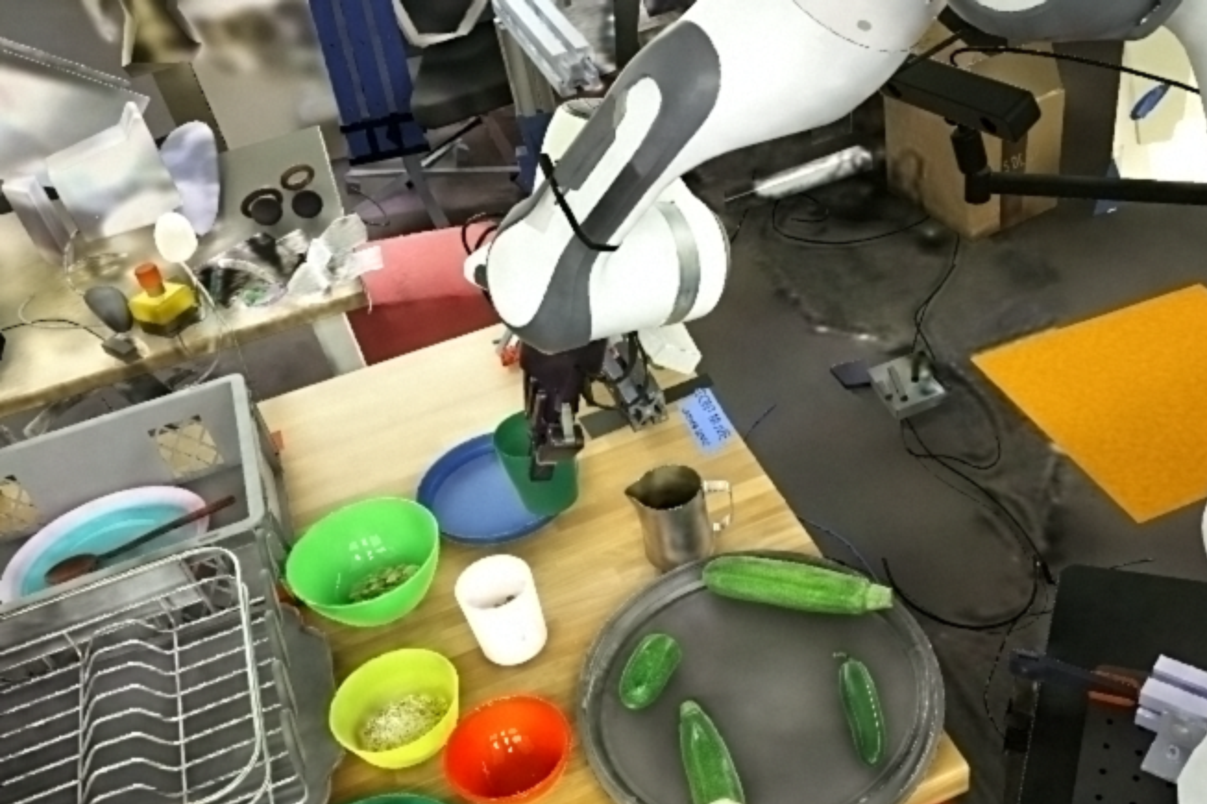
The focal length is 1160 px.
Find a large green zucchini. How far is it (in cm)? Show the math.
Position in the image: (814, 596)
Edge pixels: (704, 569), (892, 603)
Span in the image = sqrt((892 - 704)**2 + (603 - 569)**2) = 191 px
True span ~ 18.6 cm
Depth = focal length * true span / span in the image = 1160 * 18.6 / 191 = 113.0 cm
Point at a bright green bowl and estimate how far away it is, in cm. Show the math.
Position in the image: (381, 522)
Edge pixels: (286, 561), (435, 561)
Span in the image = 435 - 286 = 149 px
True span ~ 15.8 cm
Depth = focal length * true span / span in the image = 1160 * 15.8 / 149 = 123.0 cm
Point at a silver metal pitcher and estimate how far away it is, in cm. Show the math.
Position in the image: (657, 496)
Edge pixels: (668, 466), (701, 558)
Span in the image = sqrt((701 - 668)**2 + (558 - 466)**2) = 98 px
True span ~ 10.0 cm
Depth = focal length * true span / span in the image = 1160 * 10.0 / 98 = 118.4 cm
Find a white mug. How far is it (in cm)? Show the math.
Position in the image: (505, 638)
Edge pixels: (481, 560), (530, 657)
Span in the image = sqrt((530 - 481)**2 + (657 - 560)**2) = 109 px
True span ~ 10.6 cm
Depth = focal length * true span / span in the image = 1160 * 10.6 / 109 = 112.8 cm
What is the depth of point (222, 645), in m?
1.17
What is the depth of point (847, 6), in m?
0.61
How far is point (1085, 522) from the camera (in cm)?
221.6
